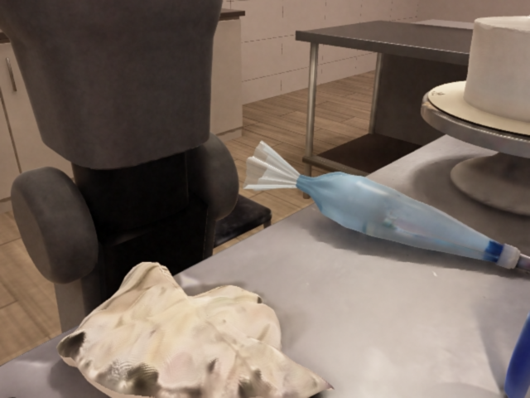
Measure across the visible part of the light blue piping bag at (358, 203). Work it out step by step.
Actual span: about 29.7 cm
Edge pixels: (246, 164), (500, 253)
Span in the image = sqrt((500 - 246)^2 + (253 - 164)^2) = 269 px
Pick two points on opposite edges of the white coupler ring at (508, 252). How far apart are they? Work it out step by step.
Actual span: about 2.4 cm
Edge pixels: (504, 267), (512, 246)
Span in the image = sqrt((512 - 504)^2 + (267 - 246)^2) = 22 px
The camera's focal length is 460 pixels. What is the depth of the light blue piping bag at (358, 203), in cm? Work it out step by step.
Depth = focal length * actual span / span in the image = 460 * 29.7 / 269 = 50.8 cm
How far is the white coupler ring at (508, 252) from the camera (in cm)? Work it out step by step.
Depth = focal length * actual span / span in the image = 460 * 2.4 / 22 = 50.2 cm
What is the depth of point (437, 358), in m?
0.375
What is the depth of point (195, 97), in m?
0.520
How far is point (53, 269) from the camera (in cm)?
52.2
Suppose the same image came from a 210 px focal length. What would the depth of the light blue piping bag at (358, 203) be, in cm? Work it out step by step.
Depth = focal length * actual span / span in the image = 210 * 29.7 / 269 = 23.2 cm
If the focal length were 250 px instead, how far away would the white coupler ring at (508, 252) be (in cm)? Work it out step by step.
Depth = focal length * actual span / span in the image = 250 * 2.4 / 22 = 27.3 cm
